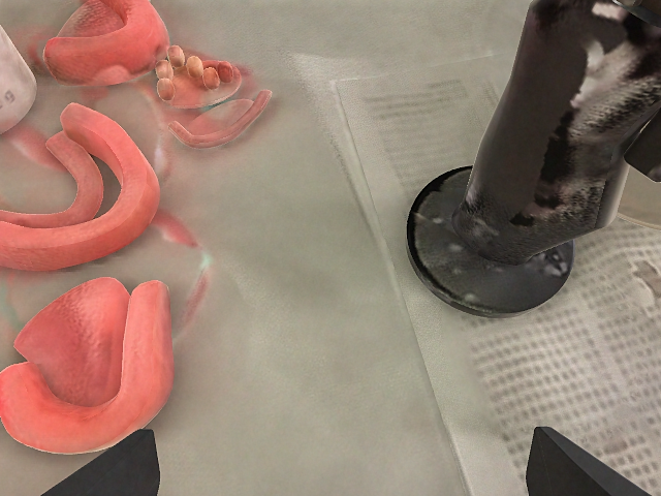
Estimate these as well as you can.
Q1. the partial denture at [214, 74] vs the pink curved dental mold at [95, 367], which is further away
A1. partial denture

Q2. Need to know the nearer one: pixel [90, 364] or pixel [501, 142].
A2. pixel [501, 142]

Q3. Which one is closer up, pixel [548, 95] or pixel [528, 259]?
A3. pixel [548, 95]

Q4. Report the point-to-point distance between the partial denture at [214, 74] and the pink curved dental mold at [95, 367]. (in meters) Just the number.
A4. 0.13

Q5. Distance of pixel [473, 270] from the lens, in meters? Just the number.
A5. 0.19

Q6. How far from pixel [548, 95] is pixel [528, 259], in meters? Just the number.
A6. 0.08

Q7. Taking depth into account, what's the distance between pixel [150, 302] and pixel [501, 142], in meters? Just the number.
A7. 0.12

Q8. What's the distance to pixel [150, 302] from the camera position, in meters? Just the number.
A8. 0.18

